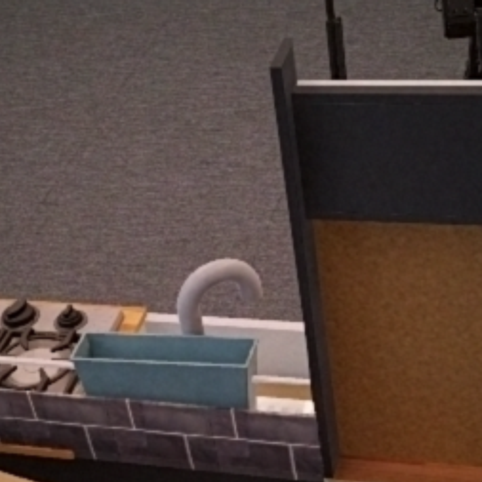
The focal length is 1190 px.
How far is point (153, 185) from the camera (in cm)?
293.3
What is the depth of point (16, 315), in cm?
164.9
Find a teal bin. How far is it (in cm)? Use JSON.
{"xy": [132, 362], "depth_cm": 134.2}
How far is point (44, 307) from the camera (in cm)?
168.0
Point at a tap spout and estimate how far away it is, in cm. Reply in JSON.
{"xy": [199, 288], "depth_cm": 133.3}
